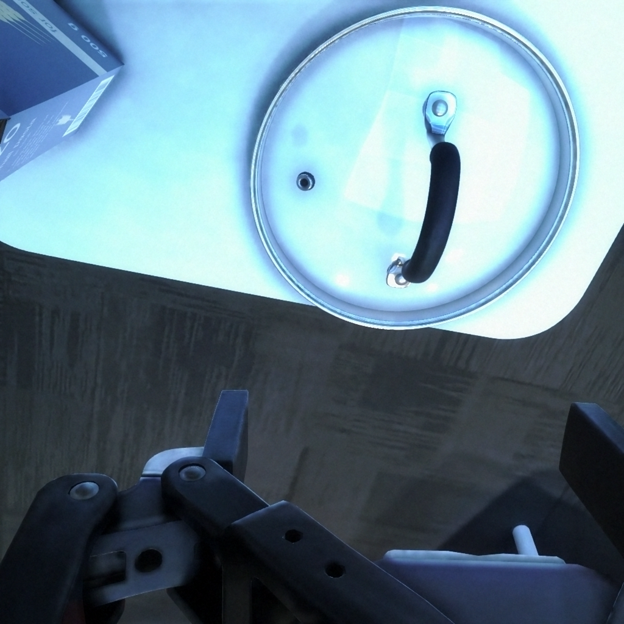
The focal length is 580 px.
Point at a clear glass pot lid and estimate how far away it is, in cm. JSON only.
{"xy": [415, 222], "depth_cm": 28.8}
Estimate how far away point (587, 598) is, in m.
0.087
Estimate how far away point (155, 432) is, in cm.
119.7
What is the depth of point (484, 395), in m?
1.166
